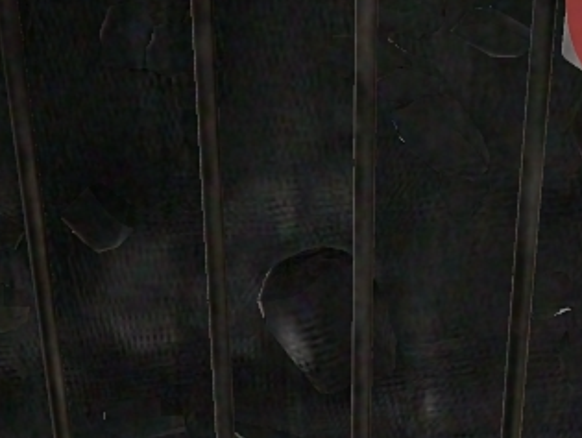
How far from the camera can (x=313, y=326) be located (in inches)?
8.10

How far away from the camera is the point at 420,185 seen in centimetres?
20.1

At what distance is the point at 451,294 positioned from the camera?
0.211 m

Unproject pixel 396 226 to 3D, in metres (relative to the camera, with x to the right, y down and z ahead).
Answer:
(0.021, 0.001, 0.202)

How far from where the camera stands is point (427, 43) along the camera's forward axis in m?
0.191

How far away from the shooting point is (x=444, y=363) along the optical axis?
0.220 meters

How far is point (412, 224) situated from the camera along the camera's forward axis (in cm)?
20.3

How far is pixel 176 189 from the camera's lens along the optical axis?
0.661 ft

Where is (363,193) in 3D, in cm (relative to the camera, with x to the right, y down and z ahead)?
(1.1, -0.4, 15.0)

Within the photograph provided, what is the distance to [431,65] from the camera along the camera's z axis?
7.56 inches

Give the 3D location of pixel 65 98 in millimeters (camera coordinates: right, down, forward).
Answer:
(-43, -23, 191)

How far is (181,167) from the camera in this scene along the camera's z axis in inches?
7.87
